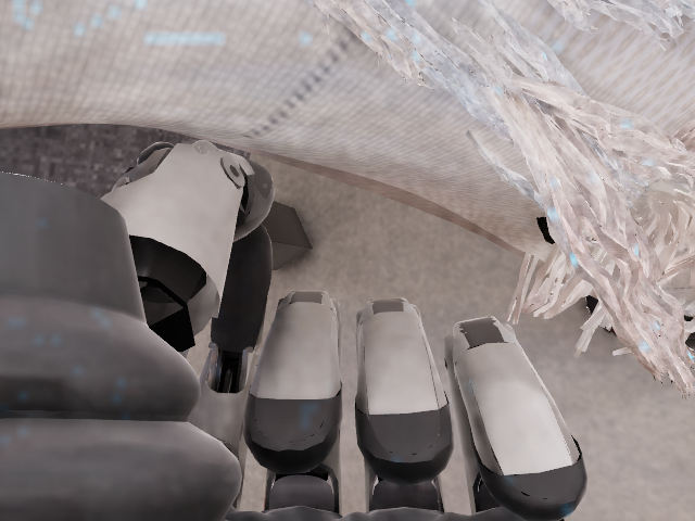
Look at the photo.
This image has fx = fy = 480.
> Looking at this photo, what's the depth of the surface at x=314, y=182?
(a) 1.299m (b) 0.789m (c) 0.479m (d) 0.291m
c
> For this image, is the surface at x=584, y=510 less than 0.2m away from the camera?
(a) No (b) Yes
a
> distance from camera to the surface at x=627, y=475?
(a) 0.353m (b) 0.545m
a
